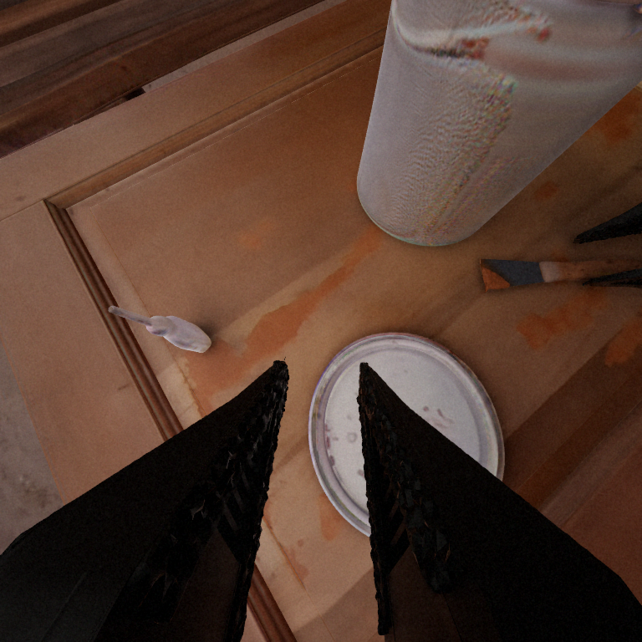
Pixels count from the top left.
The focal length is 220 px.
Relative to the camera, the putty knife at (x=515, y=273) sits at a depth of 24.7 centimeters.
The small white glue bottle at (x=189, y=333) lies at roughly 19.6 centimeters from the camera.
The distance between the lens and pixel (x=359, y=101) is 32.0 centimeters.
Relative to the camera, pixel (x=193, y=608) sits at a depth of 3.9 centimeters.
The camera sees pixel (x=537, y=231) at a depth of 26.6 centimeters.
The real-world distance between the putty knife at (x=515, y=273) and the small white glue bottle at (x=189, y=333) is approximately 35.1 centimeters.
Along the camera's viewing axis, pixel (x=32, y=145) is 29.1 centimeters out.
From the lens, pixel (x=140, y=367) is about 22.9 centimeters away.
